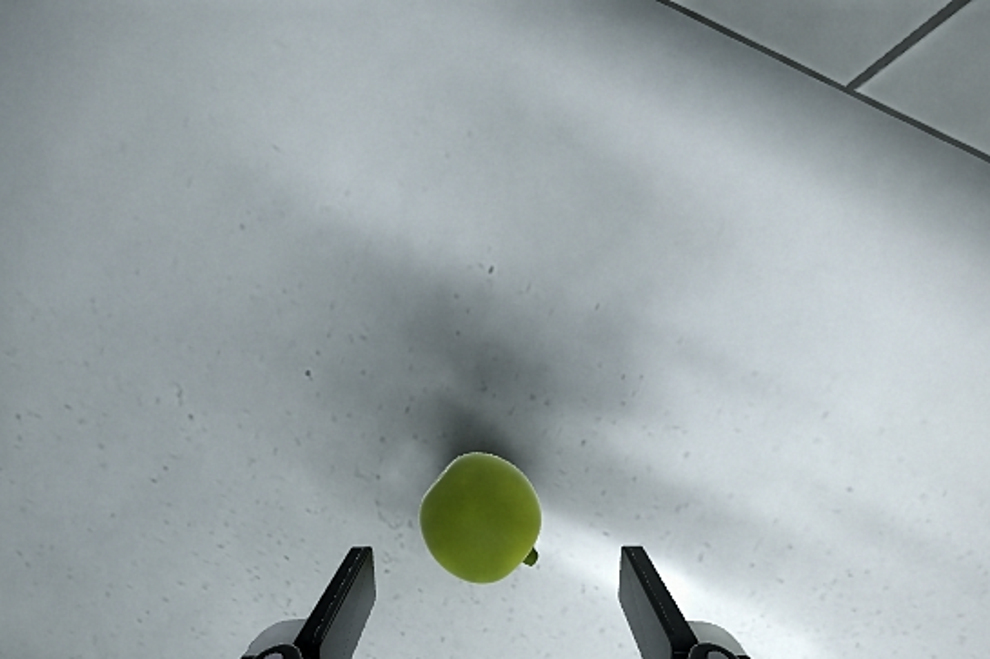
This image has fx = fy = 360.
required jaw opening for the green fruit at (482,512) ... 5.7 cm
